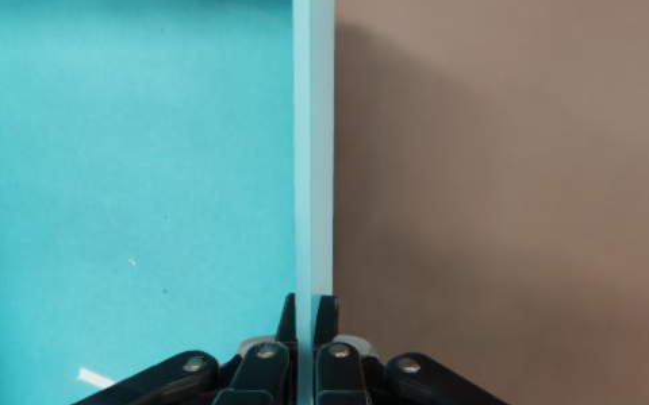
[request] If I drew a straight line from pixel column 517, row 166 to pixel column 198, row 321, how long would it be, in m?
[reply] 0.202
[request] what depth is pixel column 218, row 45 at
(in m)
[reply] 0.211
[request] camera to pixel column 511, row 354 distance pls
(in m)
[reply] 0.269
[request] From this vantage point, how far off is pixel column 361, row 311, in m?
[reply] 0.280
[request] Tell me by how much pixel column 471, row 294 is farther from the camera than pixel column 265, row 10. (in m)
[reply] 0.062
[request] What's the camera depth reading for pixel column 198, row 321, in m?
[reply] 0.244
